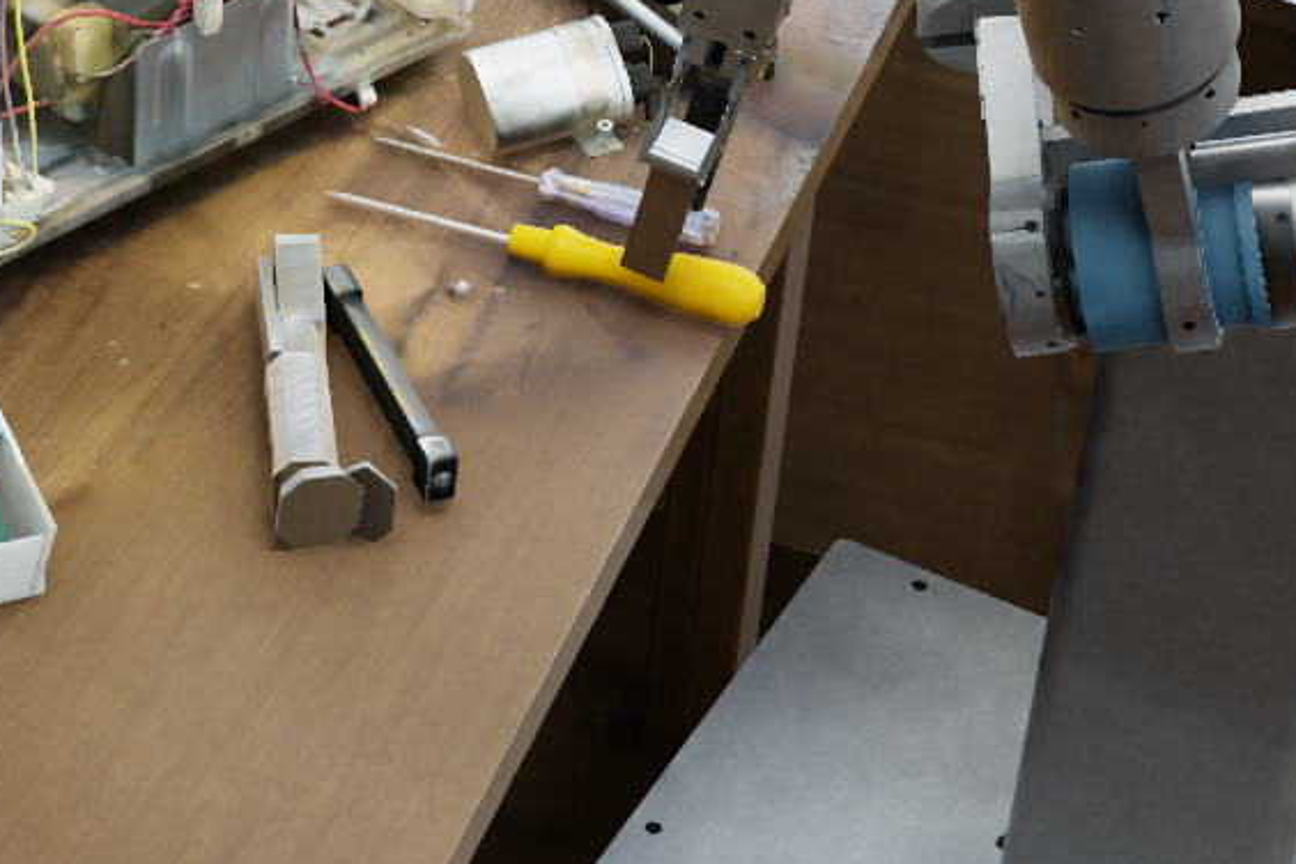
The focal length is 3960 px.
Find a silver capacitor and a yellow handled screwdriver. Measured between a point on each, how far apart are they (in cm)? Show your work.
Silver capacitor: at (554, 102), depth ≈ 192.0 cm
Yellow handled screwdriver: at (745, 292), depth ≈ 181.9 cm
Difference across the image ≈ 12.6 cm
Depth difference = 192.0 - 181.9 = 10.1 cm
Distance = √(difference across the image² + depth difference²) = √(12.6² + 10.1²) = 16.1 cm
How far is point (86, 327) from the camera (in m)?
1.81
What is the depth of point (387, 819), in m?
1.58
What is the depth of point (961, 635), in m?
2.33
